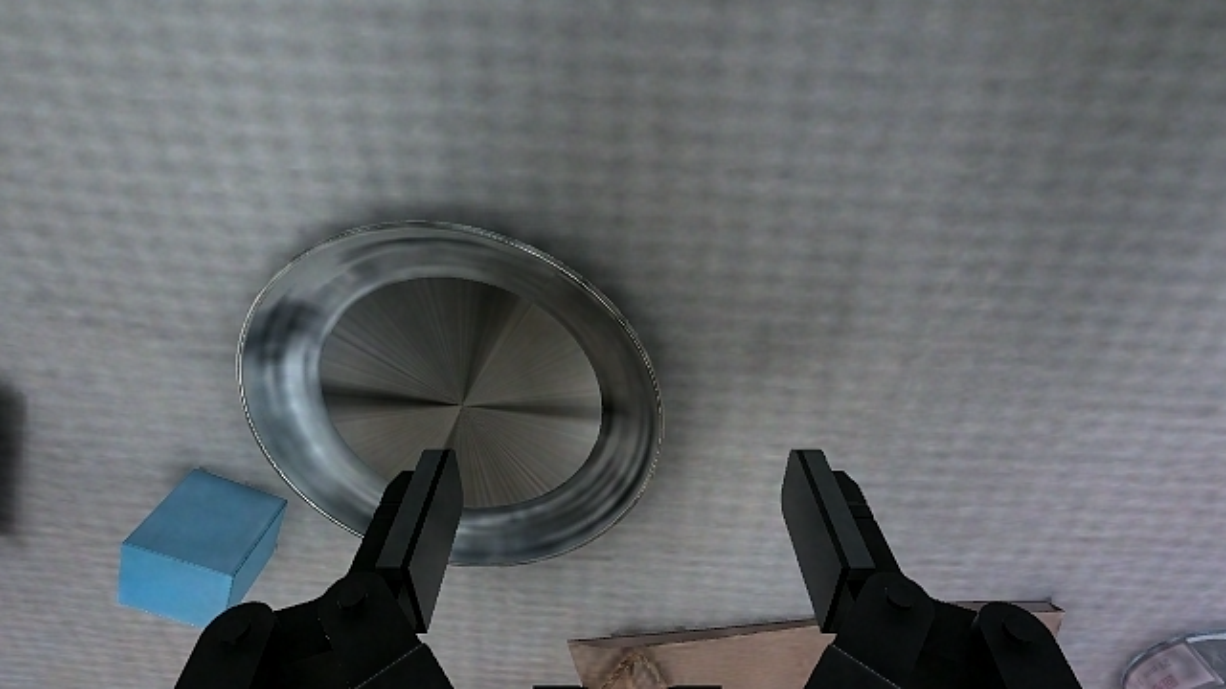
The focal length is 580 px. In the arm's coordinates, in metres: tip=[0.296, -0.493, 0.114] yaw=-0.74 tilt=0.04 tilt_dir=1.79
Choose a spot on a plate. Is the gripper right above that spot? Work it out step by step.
Plate: at (401, 374)
Spot straight below the gripper: (624, 381)
Error right in the picture ≈ -0.074 m
Error up in the picture ≈ 0.000 m
Picture right, in the arm's axes = (cos(yaw), sin(yaw)) = (cos(-0.74), sin(-0.74)) = (0.738, -0.674)
Picture up, in the arm's axes = (-sin(yaw), cos(yaw)) = (0.674, 0.738)
Move = error right × picture right + error up × picture up = -0.074 × (0.738, -0.674) + 0.000 × (0.674, 0.738) = (-0.055, 0.050) m
Target = tip + move = (0.296, -0.493) + (-0.055, 0.050) = (0.241, -0.443) m
Length of the move = √((-0.055)² + 0.050²) = 0.074 m
Lined up (within 0.02 m)? 0.074 ≥ 0.02, so no
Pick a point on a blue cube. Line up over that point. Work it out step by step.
Blue cube: at (173, 575)
Spot straight below the gripper: (624, 381)
Error right in the picture ≈ -0.151 m
Error up in the picture ≈ -0.059 m
Picture right, in the arm's axes = (cos(yaw), sin(yaw)) = (cos(-0.74), sin(-0.74)) = (0.738, -0.674)
Picture up, in the arm's axes = (-sin(yaw), cos(yaw)) = (0.674, 0.738)
Move = error right × picture right + error up × picture up = -0.151 × (0.738, -0.674) + (-0.059) × (0.674, 0.738) = (-0.151, 0.058) m
Target = tip + move = (0.296, -0.493) + (-0.151, 0.058) = (0.145, -0.435) m
Length of the move = √((-0.151)² + 0.058²) = 0.162 m
Lined up already (within 0.02 m)? 0.162 ≥ 0.02, so no
